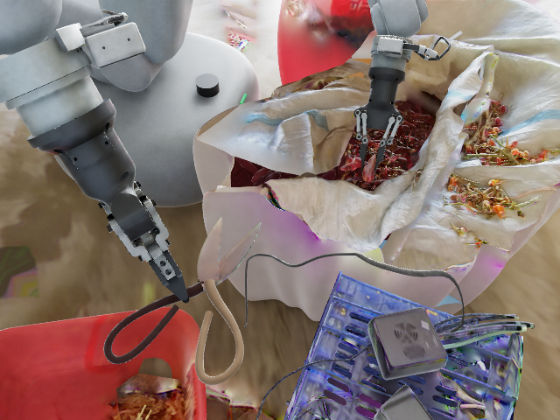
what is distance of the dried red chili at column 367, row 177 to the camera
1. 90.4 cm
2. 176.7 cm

1

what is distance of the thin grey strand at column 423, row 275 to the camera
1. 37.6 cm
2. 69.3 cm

2

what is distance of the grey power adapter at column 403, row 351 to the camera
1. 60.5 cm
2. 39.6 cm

1

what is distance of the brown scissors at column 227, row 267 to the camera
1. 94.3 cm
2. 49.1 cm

2

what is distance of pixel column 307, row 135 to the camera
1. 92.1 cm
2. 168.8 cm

1

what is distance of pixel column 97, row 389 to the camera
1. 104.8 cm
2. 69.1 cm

1

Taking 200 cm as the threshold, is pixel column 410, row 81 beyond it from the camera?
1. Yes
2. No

2

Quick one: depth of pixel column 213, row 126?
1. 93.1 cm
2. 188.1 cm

1

